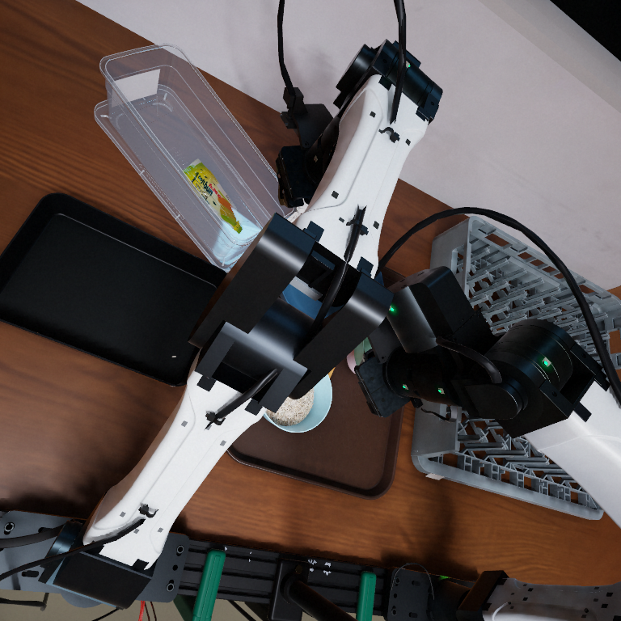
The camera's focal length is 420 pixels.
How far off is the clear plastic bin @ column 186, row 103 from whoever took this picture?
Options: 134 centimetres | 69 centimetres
69 centimetres
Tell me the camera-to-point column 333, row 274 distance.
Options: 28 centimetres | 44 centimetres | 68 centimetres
28 centimetres
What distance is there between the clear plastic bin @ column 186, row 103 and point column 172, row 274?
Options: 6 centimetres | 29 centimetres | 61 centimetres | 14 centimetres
29 centimetres
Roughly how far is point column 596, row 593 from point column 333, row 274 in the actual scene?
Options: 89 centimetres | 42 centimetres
42 centimetres
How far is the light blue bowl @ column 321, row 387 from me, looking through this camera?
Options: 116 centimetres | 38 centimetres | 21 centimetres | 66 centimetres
66 centimetres
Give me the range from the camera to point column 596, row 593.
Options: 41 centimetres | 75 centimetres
41 centimetres
